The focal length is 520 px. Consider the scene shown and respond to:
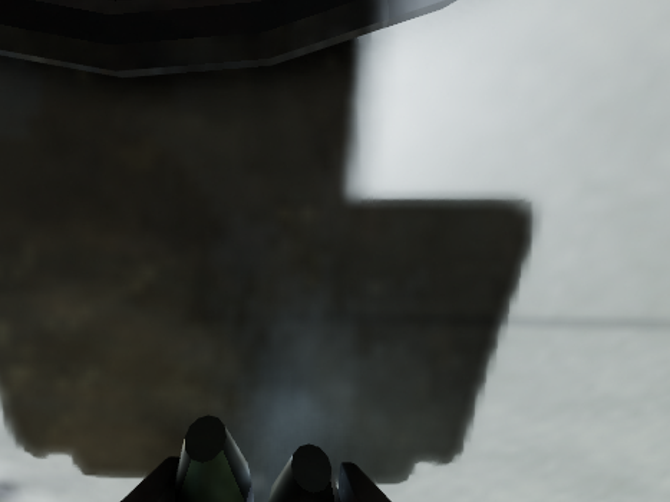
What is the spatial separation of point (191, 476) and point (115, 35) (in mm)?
72

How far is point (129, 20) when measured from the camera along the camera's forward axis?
0.067m

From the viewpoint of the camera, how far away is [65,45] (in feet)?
0.220

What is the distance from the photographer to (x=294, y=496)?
9.3 centimetres

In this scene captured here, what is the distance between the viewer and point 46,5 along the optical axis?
0.065 metres

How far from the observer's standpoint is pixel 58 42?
67mm

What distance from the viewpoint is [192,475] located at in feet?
0.284

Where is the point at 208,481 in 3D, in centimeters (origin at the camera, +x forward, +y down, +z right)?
(8.7, 4.2, -2.3)

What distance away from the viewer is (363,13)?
0.071m

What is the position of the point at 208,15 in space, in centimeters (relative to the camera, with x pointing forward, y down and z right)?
(6.9, -3.0, -1.7)

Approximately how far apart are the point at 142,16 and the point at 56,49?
0.013m

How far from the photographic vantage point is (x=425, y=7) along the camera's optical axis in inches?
2.87

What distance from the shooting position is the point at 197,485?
0.285ft

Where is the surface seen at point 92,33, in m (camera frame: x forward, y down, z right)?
(0.067, -0.028, -0.032)

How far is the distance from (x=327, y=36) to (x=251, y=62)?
0.035 feet
